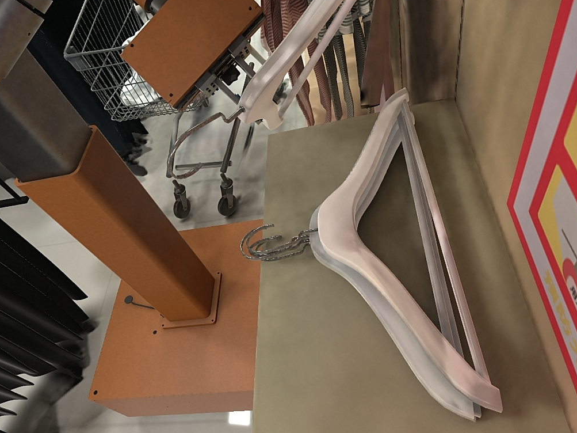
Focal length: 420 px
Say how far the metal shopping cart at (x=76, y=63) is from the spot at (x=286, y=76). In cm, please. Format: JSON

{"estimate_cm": 125}

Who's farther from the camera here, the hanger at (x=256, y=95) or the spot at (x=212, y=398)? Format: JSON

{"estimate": "spot at (x=212, y=398)"}

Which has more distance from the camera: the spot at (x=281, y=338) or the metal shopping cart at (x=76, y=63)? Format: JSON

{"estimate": "metal shopping cart at (x=76, y=63)"}

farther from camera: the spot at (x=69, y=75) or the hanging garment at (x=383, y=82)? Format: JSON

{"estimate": "spot at (x=69, y=75)"}

